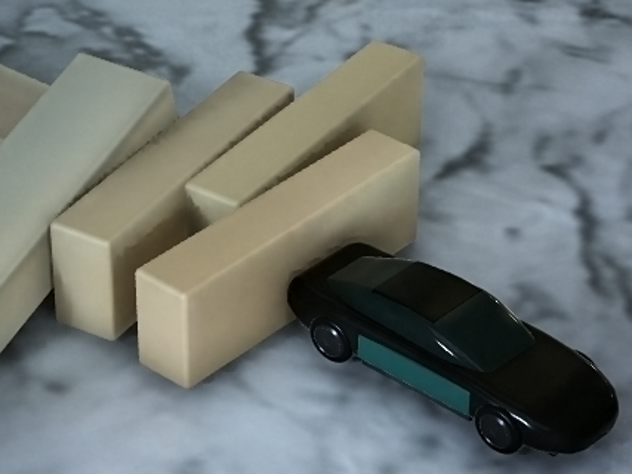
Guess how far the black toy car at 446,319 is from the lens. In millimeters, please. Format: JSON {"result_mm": 453}
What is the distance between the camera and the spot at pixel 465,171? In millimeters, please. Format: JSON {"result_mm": 533}
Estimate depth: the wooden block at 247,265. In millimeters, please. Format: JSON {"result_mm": 462}
